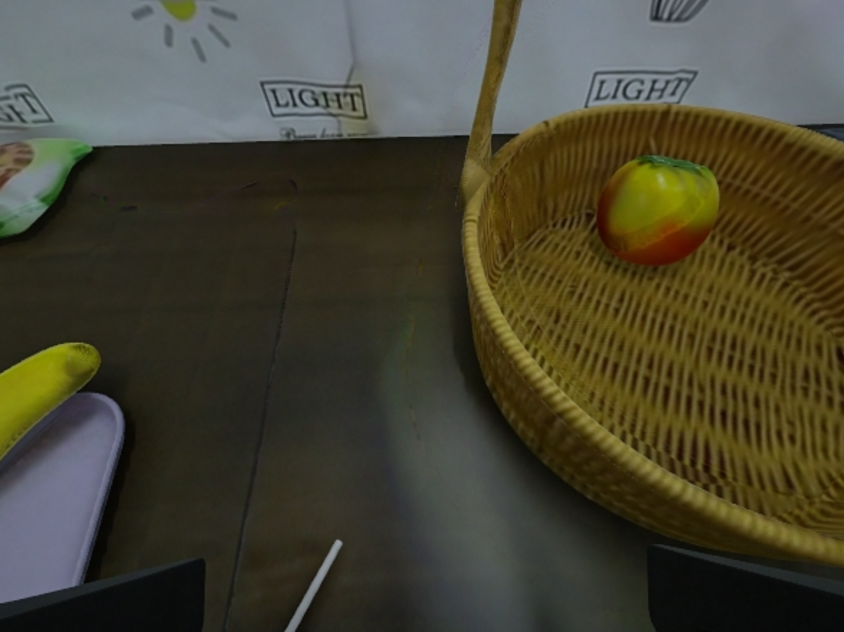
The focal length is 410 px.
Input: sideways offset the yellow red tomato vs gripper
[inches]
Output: 5.0 inches right.
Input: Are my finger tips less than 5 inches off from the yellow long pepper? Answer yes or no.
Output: No.
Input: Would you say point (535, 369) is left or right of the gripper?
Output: Right.
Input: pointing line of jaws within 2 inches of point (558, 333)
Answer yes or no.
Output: No.
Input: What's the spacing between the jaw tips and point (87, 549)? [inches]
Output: Approximately 7.4 inches.
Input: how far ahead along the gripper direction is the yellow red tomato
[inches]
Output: Approximately 5.9 inches.
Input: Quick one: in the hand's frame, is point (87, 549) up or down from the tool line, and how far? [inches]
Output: 1.9 inches down.
